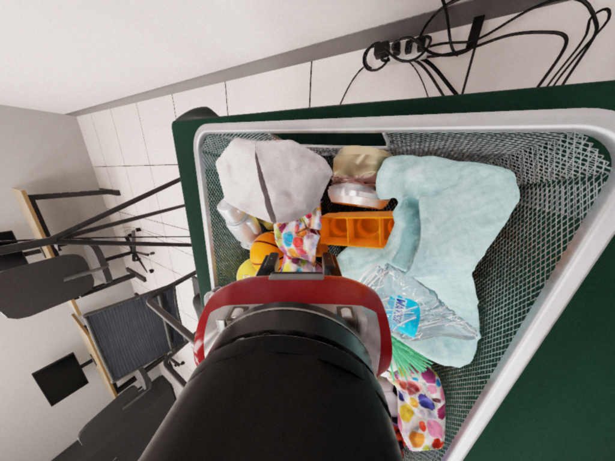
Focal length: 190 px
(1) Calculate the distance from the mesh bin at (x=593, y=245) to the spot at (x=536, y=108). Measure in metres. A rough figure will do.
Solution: 0.11
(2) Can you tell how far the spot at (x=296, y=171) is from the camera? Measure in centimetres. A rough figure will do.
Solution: 14
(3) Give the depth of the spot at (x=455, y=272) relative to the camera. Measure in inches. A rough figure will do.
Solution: 5
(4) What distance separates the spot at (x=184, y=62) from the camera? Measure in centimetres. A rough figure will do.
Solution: 98
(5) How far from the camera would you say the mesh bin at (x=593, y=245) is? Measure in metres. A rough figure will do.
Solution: 0.09
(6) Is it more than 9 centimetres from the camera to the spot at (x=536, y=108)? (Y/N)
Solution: Y
